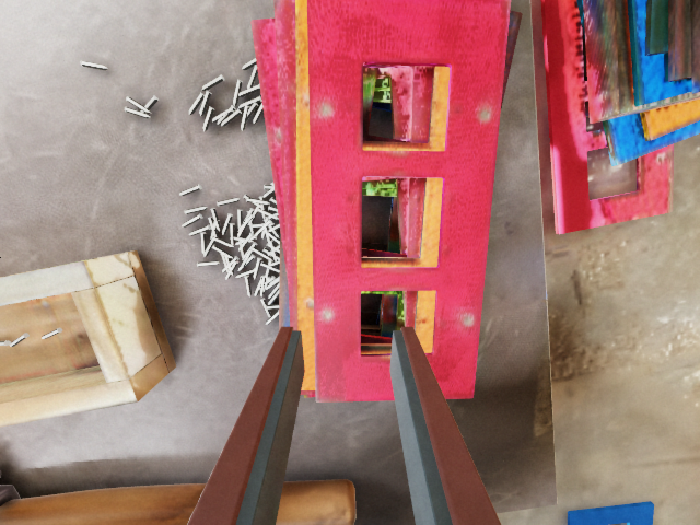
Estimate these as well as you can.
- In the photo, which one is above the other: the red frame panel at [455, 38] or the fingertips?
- the red frame panel at [455, 38]
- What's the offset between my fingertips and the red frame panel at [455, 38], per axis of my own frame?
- right: 0.044 metres, up: 0.108 metres, forward: 0.064 metres
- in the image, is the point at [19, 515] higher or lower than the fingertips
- lower
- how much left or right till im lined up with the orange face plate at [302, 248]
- left: 0.021 metres
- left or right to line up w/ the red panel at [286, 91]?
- left
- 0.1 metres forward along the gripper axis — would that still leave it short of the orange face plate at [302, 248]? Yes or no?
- no
